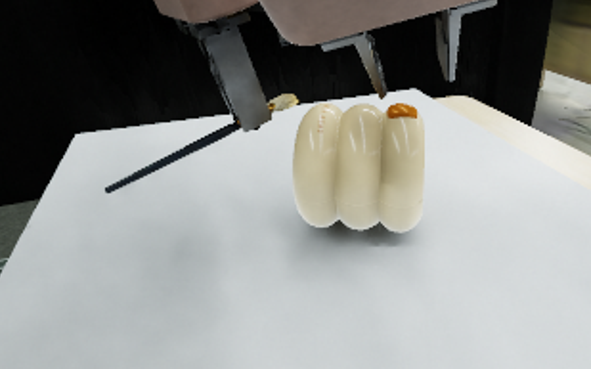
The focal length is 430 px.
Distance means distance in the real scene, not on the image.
Straight-line distance, the point at (218, 335) to the point at (69, 157): 0.35 m.
Straight-line distance, the point at (142, 142) to the cream ribbed jar at pixel (370, 171): 0.35 m.
Straight-line distance, the point at (159, 362) to the point at (368, 64): 0.22 m.
Straight-line distance, the point at (502, 343) to the point at (115, 10): 1.55 m.
Of the point at (115, 10) and the point at (218, 335), nearest the camera position is the point at (218, 335).
